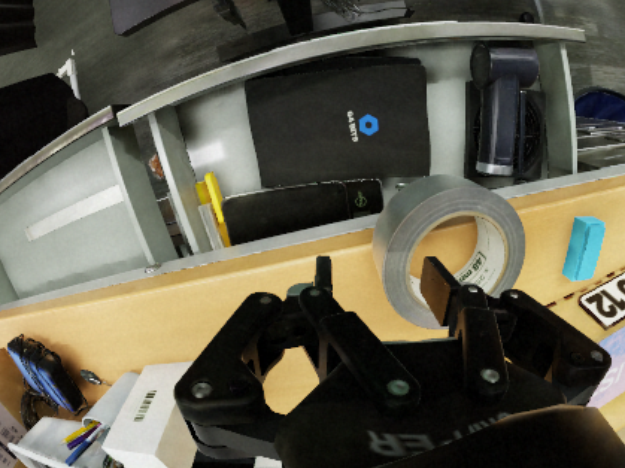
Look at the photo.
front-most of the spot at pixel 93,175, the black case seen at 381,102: black case seen at 381,102
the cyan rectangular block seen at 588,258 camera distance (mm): 222
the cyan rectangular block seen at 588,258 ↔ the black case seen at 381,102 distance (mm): 275
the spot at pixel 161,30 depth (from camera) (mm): 983
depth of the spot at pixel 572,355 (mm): 70
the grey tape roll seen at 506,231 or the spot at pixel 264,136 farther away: spot at pixel 264,136
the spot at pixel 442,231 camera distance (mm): 245
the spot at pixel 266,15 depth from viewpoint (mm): 970
